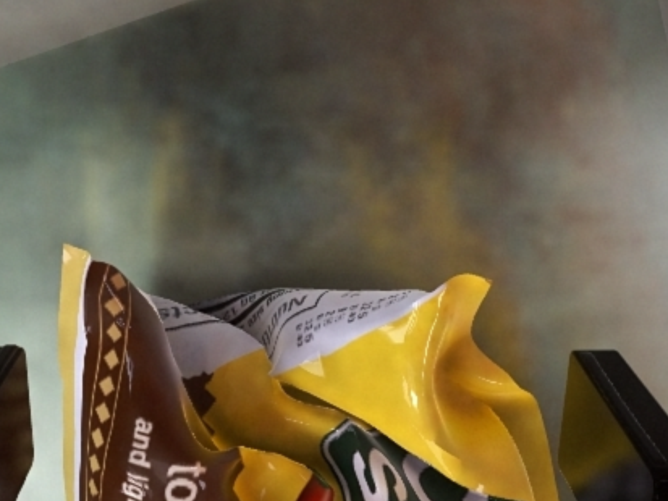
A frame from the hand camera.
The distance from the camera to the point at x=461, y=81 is 21.1 centimeters.
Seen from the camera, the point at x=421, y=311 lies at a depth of 17.1 centimeters.
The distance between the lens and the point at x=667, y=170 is 22.0 centimeters.
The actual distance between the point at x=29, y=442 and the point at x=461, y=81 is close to 11.6 centimeters.
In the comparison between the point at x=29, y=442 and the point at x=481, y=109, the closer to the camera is the point at x=29, y=442.
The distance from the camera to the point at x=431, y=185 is 21.8 centimeters.
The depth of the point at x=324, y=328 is 18.7 centimeters.
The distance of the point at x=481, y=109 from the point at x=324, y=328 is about 6.2 centimeters.
